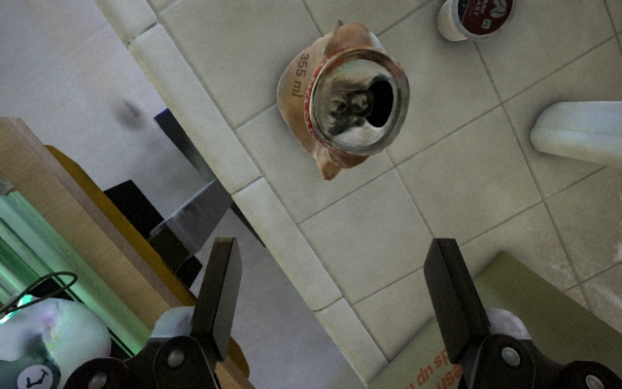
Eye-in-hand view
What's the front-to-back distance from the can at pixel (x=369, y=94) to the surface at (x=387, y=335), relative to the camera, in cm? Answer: 21 centimetres
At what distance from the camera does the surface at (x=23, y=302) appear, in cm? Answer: 46 centimetres
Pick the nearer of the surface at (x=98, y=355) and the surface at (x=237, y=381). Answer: The surface at (x=98, y=355)
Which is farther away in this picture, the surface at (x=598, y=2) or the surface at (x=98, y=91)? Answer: The surface at (x=98, y=91)
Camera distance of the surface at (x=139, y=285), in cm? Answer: 51 centimetres
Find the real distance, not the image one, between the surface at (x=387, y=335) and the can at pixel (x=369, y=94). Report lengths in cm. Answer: 30 centimetres
